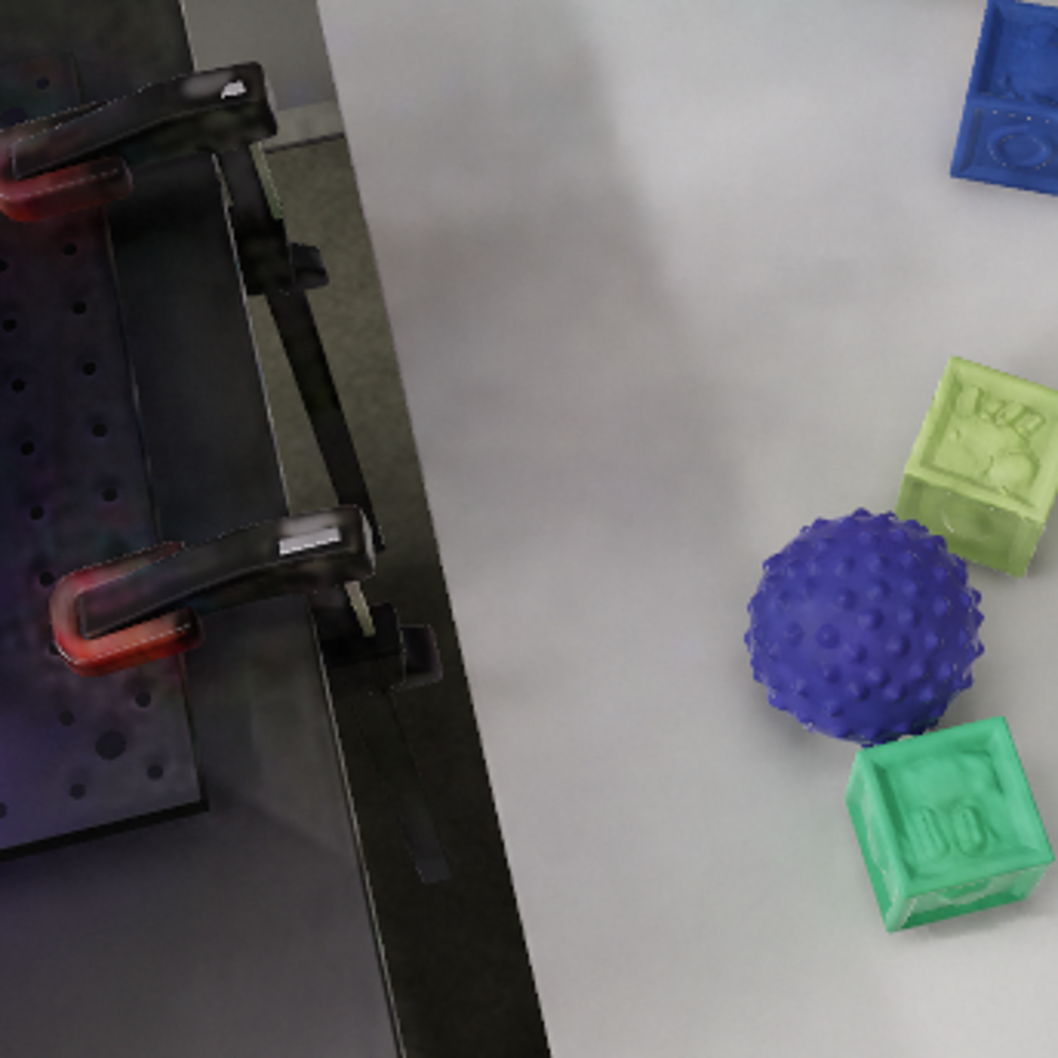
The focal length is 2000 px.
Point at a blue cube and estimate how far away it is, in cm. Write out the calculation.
Position in the image: (1022, 90)
Edge pixels: (1016, 187), (1052, 6)
Size in pixels = √((1052 − 1016)² + (187 − 6)²) = 185 px
Physical size ≈ 7.4 cm
Depth = focal length × physical size / size in pixels = 2000 × 7.4 / 185 = 80.0 cm
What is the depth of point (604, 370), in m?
0.822
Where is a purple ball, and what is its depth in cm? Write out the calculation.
Position in the image: (856, 582)
Edge pixels: (756, 590), (974, 663)
Size in pixels = √((974 − 756)² + (663 − 590)²) = 230 px
Physical size ≈ 8.0 cm
Depth = focal length × physical size / size in pixels = 2000 × 8.0 / 230 = 69.6 cm
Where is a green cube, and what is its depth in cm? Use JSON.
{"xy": [954, 844], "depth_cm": 68.0}
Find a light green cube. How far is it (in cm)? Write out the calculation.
Position in the image: (967, 441)
Edge pixels: (916, 438), (1057, 491)
Size in pixels = √((1057 − 916)² + (491 − 438)²) = 151 px
Physical size ≈ 5.4 cm
Depth = focal length × physical size / size in pixels = 2000 × 5.4 / 151 = 71.5 cm
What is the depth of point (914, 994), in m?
0.712
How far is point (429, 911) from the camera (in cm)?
138.1
